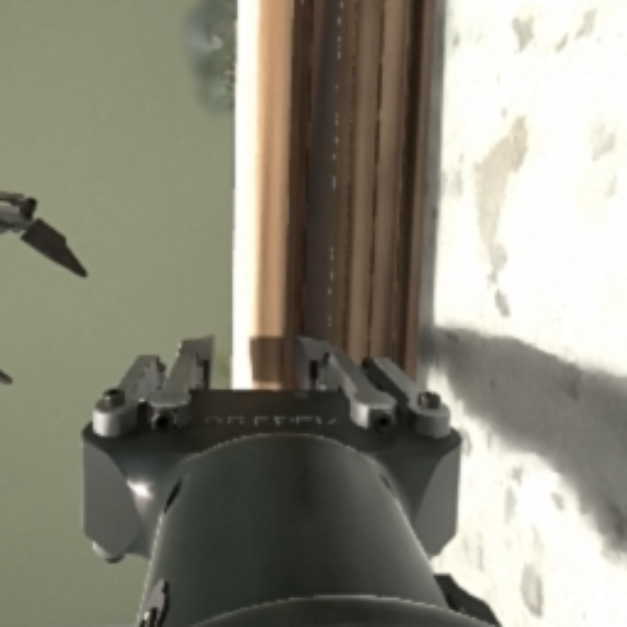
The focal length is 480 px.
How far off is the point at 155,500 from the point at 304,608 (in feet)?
0.21

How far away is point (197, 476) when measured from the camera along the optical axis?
9.0 centimetres

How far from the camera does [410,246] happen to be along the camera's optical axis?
28.1 centimetres

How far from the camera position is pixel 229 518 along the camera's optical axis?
7.5cm

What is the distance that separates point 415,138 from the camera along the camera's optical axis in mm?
265

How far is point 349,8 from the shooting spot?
237 mm

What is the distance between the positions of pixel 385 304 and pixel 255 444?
0.20 metres

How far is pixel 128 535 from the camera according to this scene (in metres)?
0.11

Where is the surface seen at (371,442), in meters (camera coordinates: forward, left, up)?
(0.122, -0.011, -0.027)

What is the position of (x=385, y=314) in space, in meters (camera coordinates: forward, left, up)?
(0.289, -0.037, 0.007)

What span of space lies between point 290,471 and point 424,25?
0.26 meters

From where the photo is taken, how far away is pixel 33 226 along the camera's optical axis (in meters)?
0.34

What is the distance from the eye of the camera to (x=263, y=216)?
20.0cm

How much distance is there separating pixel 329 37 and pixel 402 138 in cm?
7.1

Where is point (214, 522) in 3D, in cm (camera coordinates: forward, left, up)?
(7.5, 1.6, -2.9)

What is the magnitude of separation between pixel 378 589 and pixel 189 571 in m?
0.03

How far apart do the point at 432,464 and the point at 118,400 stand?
7.3 cm

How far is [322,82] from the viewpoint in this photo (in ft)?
0.73
